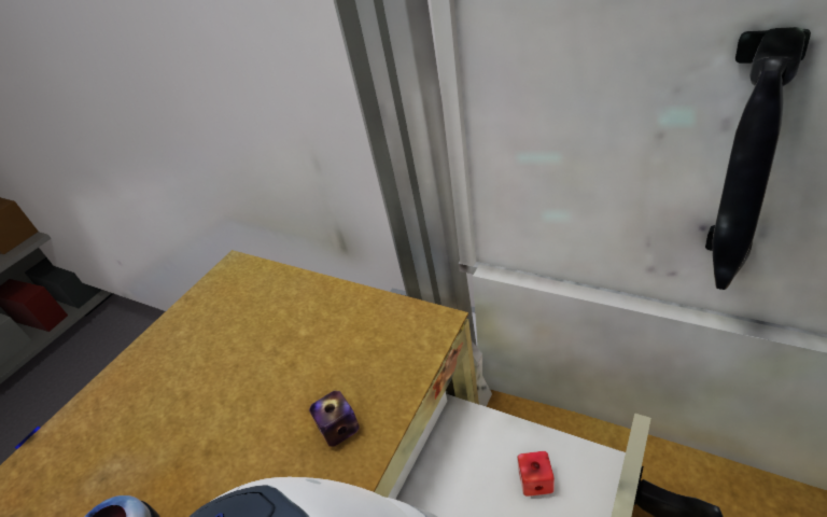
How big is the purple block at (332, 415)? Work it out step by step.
True size ≈ 4.7 cm
Edge pixels: (322, 397), (346, 438)
Apparent size = √((346 − 322)² + (438 − 397)²) = 48 px
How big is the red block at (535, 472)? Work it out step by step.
True size ≈ 4.4 cm
Edge pixels: (533, 452), (538, 495)
Apparent size = √((538 − 533)² + (495 − 452)²) = 43 px
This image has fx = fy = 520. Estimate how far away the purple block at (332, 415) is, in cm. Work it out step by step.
Distance = focal length × true size / apparent size = 520 × 4.7 / 48 = 50.9 cm
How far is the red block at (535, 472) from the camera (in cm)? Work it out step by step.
Distance = focal length × true size / apparent size = 520 × 4.4 / 43 = 53.2 cm
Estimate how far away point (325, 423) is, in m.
0.502
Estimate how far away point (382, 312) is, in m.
0.654
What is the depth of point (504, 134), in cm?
52.6
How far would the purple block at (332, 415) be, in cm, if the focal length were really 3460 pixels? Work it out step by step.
Distance = focal length × true size / apparent size = 3460 × 4.7 / 48 = 338.8 cm
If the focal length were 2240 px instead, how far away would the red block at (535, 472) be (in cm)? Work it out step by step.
Distance = focal length × true size / apparent size = 2240 × 4.4 / 43 = 229.2 cm
